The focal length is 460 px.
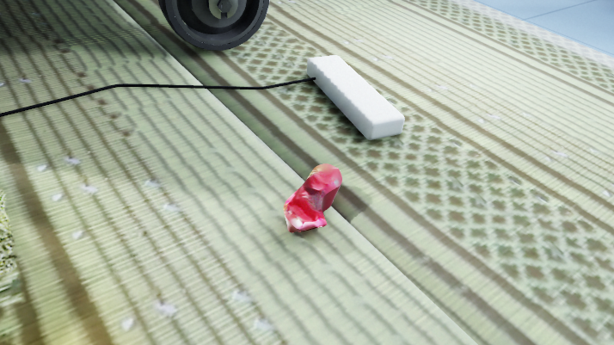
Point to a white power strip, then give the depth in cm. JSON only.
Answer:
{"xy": [376, 110], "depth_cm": 60.4}

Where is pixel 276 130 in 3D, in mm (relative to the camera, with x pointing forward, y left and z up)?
(603, 38, 55)

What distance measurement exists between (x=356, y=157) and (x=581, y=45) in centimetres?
69.7

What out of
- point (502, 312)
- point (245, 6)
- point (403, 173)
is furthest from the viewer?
point (245, 6)

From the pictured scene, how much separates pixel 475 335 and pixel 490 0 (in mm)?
1031

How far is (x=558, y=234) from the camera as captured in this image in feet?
1.588

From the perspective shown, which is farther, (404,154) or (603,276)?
(404,154)

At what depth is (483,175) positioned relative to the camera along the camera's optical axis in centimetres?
55.9

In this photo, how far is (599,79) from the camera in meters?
0.813

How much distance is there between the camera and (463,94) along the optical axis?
0.724m

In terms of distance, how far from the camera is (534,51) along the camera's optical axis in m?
0.896

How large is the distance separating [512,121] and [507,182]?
0.159 metres

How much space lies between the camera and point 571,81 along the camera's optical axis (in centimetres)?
79.7

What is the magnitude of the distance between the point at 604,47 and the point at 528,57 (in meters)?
0.240

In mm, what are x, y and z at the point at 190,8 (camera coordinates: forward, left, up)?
(719, 177, 253)

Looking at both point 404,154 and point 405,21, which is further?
point 405,21

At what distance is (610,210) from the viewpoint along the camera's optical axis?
0.522m

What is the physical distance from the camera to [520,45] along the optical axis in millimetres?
916
